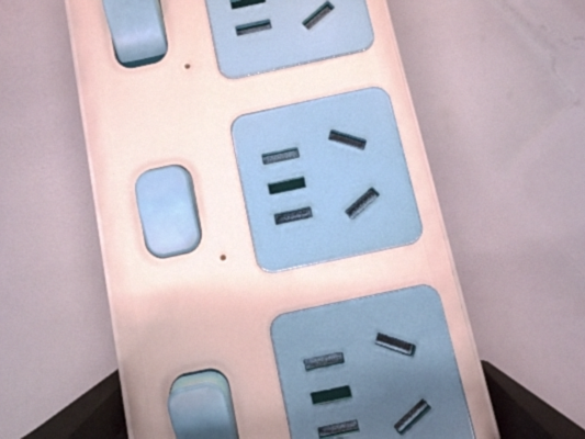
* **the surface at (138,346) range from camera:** 9 cm
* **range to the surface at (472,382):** 9 cm
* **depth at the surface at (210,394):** 8 cm
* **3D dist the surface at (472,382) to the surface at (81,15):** 11 cm
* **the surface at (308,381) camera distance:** 9 cm
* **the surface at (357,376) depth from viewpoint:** 9 cm
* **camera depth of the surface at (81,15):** 10 cm
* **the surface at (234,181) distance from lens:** 9 cm
